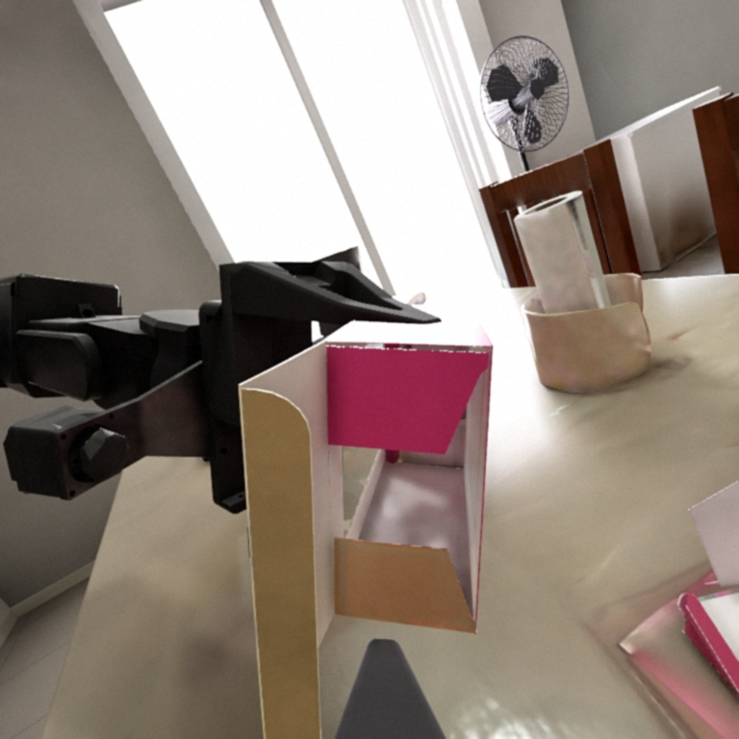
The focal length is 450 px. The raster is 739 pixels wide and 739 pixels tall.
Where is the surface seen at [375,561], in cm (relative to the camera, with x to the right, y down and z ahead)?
(0.2, 6.0, 13.9)

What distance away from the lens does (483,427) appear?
0.136 m

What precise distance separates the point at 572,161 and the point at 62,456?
1.034 metres

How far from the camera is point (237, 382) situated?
189 millimetres

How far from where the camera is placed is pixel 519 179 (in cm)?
108.9

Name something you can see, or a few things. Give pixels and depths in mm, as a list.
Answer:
- paper towel roll (558, 269): 492 mm
- open box (374, 555): 139 mm
- roll holder (611, 344): 476 mm

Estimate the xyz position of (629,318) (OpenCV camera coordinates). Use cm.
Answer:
(26.8, -5.2, 46.2)

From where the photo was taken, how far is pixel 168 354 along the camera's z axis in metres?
0.230

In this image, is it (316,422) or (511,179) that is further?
(511,179)

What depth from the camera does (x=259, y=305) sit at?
0.176m

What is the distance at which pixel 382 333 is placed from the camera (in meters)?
0.139

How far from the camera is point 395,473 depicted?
0.246 m

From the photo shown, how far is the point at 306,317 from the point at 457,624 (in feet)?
0.383

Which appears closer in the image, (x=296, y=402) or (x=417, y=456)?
(x=296, y=402)

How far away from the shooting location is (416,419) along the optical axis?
126 millimetres

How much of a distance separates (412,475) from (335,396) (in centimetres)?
12.9

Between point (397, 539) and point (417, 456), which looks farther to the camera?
point (417, 456)
